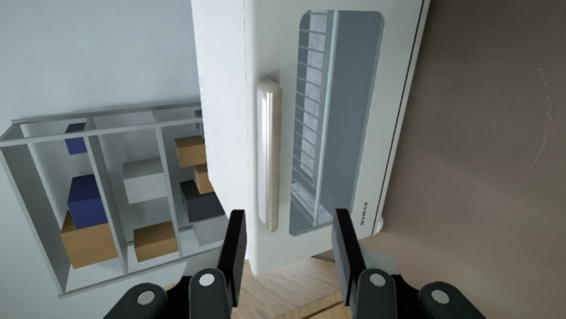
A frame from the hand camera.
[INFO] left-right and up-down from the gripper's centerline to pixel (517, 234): 194 mm to the right, then 78 mm down
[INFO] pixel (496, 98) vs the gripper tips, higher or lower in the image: higher
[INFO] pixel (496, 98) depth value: 246 mm
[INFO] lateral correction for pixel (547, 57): right
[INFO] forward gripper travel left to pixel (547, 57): 105 mm
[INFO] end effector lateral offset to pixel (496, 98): 173 mm to the right
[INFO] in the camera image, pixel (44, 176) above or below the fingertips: above
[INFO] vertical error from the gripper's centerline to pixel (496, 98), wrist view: 24 mm up
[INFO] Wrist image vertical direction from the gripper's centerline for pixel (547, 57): up
